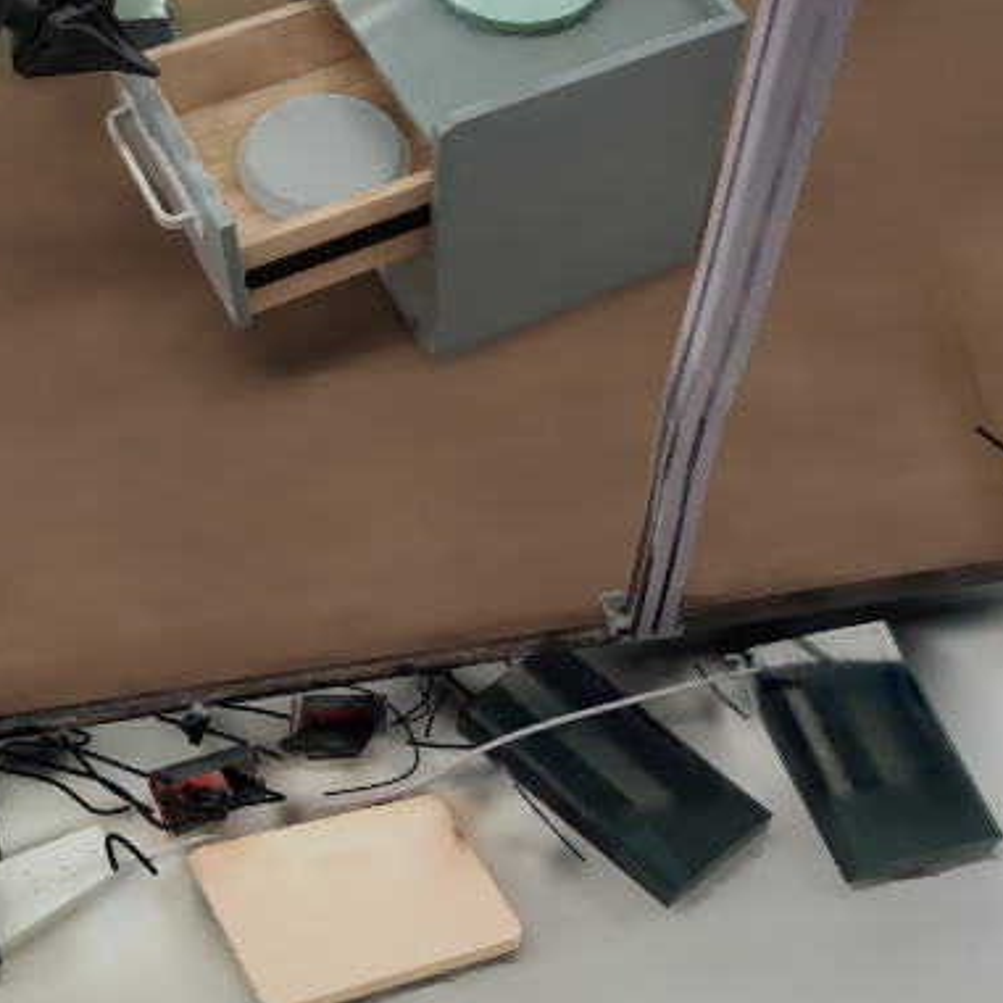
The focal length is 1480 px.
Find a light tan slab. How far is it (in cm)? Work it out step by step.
Position in the image: (380, 872)
Opposite edges: (226, 938), (478, 862)
Apparent size = √((478 - 226)² + (938 - 862)²) = 263 px
Physical size ≈ 22.9 cm
Distance from the camera = focal length · physical size / apparent size = 1480 · 22.9 / 263 = 128.9 cm
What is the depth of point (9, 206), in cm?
176.6
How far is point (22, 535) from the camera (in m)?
1.531
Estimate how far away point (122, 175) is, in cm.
180.0
